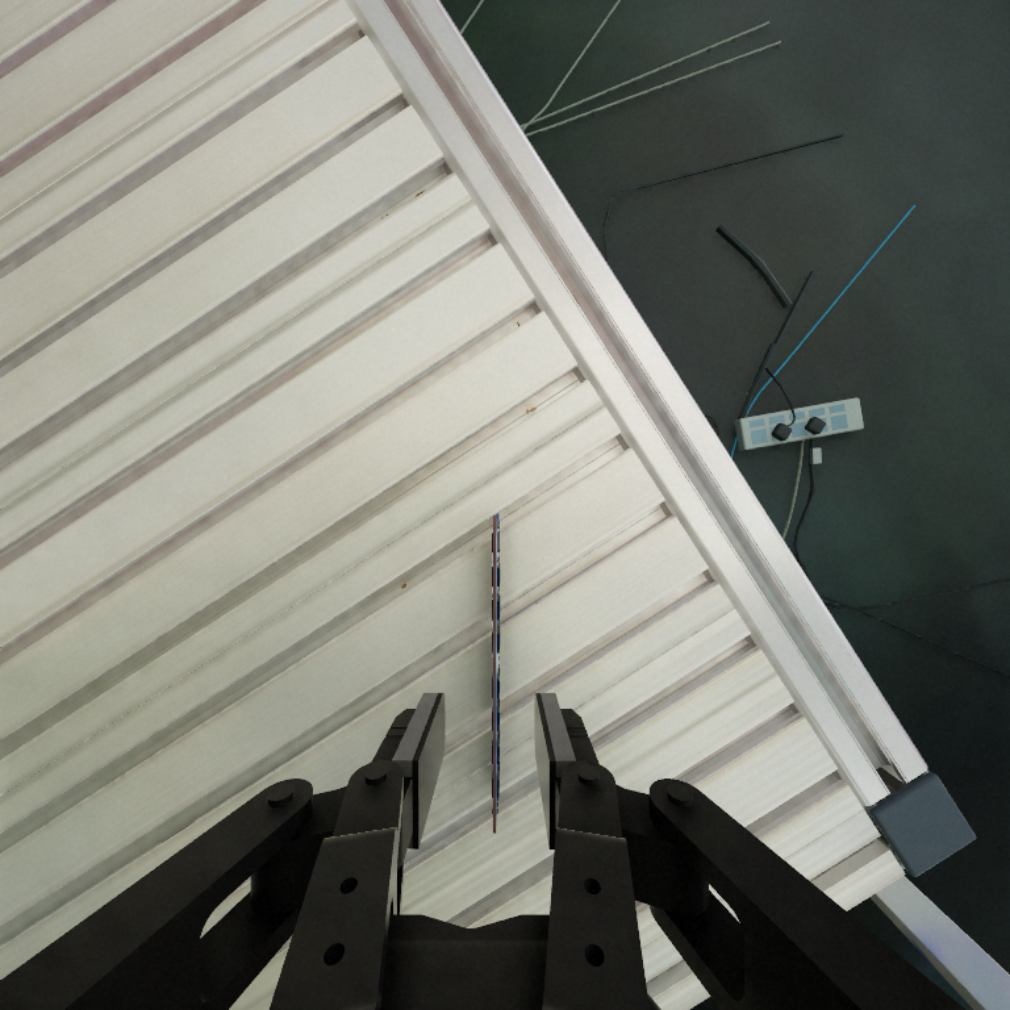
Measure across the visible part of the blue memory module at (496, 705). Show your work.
Real size ≈ 13.4 cm
Opposite edges: (496, 514), (496, 822)
Apparent size = 822 - 514 = 308 px
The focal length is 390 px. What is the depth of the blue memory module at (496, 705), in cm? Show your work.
Depth = focal length × real size / apparent size = 390 × 13.4 / 308 = 17.0 cm
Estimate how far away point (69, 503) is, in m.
0.192
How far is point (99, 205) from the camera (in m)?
0.198
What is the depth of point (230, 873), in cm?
6.6
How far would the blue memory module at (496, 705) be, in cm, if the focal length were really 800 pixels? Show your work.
Depth = focal length × real size / apparent size = 800 × 13.4 / 308 = 34.8 cm
